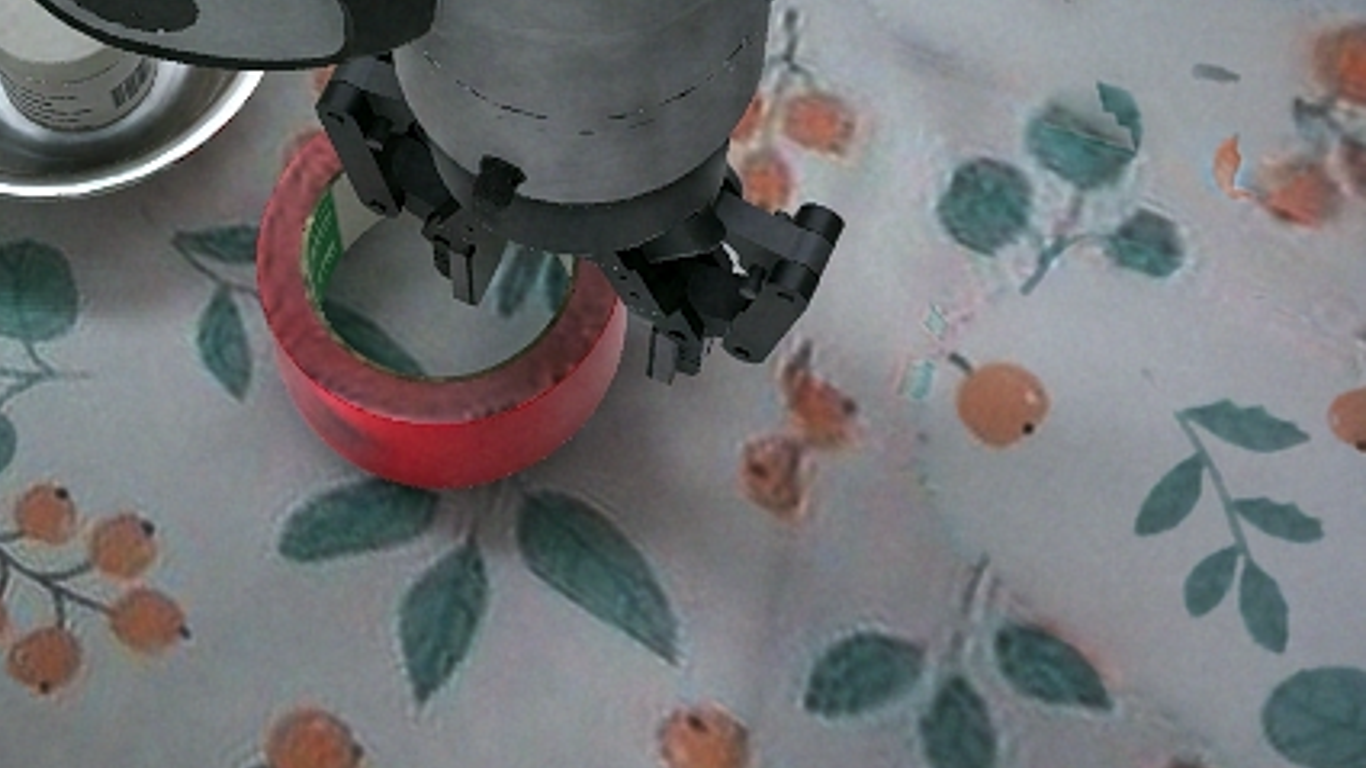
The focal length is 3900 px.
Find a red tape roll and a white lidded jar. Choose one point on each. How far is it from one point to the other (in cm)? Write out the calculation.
Red tape roll: pixel (467, 435), depth ~ 107.1 cm
White lidded jar: pixel (126, 85), depth ~ 113.4 cm
Difference across the image ~ 14.2 cm
Depth difference = 113.4 - 107.1 = 6.3 cm
Total distance = sqrt(difference across the image**2 + depth difference**2) = sqrt(14.2**2 + 6.3**2) = 15.5 cm
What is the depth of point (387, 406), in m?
1.066
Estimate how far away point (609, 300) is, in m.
1.076
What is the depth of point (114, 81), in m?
1.126
